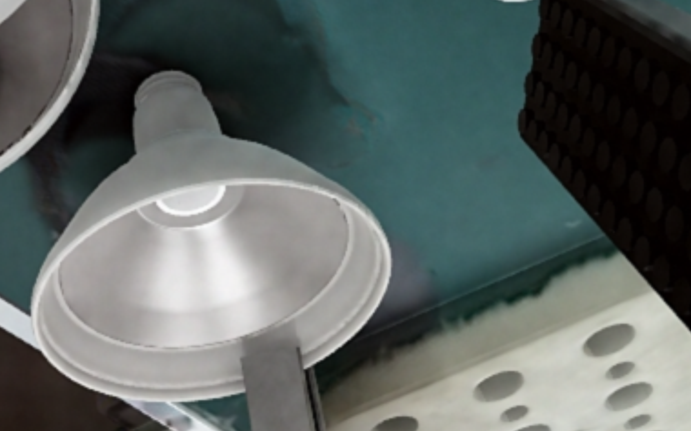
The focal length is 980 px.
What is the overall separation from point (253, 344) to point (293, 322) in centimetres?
1.8

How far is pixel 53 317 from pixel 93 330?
24mm

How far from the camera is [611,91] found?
102 millimetres

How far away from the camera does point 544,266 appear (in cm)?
53.6

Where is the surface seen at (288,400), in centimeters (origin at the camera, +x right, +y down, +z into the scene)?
(-2.1, 6.6, 35.1)

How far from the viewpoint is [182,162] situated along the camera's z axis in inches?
11.25

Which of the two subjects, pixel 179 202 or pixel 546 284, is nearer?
pixel 179 202

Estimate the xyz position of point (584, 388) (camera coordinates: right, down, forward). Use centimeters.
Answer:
(13.2, 9.6, 57.4)

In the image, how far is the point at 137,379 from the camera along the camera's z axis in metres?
0.35

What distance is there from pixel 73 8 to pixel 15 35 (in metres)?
0.04

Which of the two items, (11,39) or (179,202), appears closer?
(11,39)

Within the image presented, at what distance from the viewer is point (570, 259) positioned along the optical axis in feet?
1.75

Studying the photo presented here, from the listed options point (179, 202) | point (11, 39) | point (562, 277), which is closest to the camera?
point (11, 39)

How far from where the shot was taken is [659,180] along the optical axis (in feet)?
0.30

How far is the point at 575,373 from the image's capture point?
0.56 m

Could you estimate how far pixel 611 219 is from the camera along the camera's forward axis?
100 millimetres

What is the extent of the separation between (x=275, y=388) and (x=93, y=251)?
82 mm
